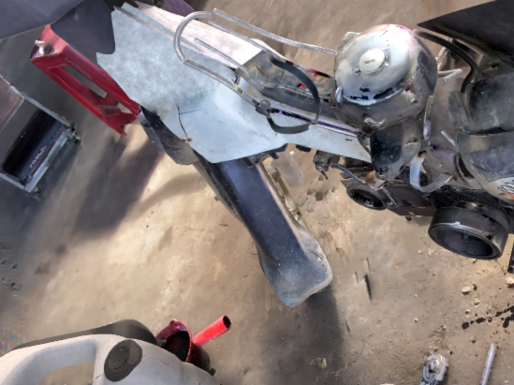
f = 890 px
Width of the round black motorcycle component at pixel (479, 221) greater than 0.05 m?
Yes
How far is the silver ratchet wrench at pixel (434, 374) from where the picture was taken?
1.54 m
